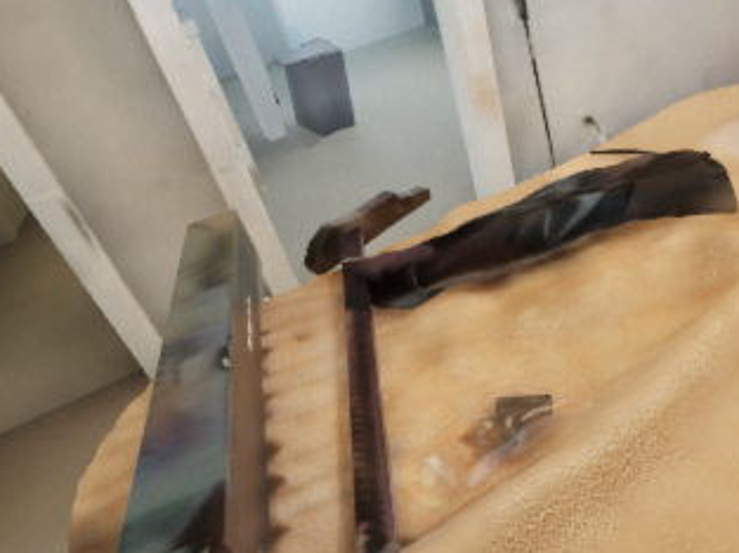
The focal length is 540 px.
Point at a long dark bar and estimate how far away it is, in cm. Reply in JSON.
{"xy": [381, 499], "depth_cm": 34.1}
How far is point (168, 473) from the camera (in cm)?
33.8
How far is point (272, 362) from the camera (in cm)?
51.6
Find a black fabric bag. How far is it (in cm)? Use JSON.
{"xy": [685, 180], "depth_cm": 53.3}
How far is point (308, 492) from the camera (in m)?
0.382
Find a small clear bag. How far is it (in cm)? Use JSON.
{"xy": [494, 436], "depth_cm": 36.8}
